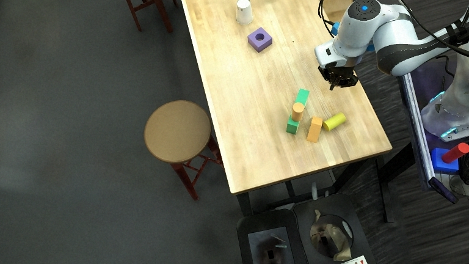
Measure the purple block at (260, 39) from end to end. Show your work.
Physical size ≈ 8.6 cm
Opposite edges: (251, 45), (268, 34)
Apparent size = √((268 − 251)² + (45 − 34)²) = 20 px
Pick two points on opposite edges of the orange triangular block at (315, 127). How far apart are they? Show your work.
Physical size ≈ 9.9 cm
Opposite edges: (311, 142), (318, 117)
Apparent size = √((318 − 311)² + (142 − 117)²) = 26 px
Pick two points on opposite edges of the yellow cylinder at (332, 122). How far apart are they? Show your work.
Physical size ≈ 8.2 cm
Opposite edges: (324, 127), (344, 115)
Apparent size = √((344 − 324)² + (127 − 115)²) = 23 px
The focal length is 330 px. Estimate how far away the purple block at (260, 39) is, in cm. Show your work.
Depth = focal length × physical size ÷ apparent size = 330 × 8.6 ÷ 20 = 141.9 cm
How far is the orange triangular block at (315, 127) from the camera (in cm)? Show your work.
Depth = focal length × physical size ÷ apparent size = 330 × 9.9 ÷ 26 = 125.7 cm
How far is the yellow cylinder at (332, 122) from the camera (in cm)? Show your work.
Depth = focal length × physical size ÷ apparent size = 330 × 8.2 ÷ 23 = 117.7 cm
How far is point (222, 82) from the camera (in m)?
1.325
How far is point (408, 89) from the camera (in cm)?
133.2
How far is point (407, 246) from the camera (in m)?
1.919
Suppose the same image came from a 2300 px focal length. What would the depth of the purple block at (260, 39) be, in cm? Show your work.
Depth = focal length × physical size ÷ apparent size = 2300 × 8.6 ÷ 20 = 989.0 cm
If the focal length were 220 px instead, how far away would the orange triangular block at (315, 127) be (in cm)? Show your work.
Depth = focal length × physical size ÷ apparent size = 220 × 9.9 ÷ 26 = 83.8 cm
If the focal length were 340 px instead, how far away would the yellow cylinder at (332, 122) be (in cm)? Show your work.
Depth = focal length × physical size ÷ apparent size = 340 × 8.2 ÷ 23 = 121.2 cm
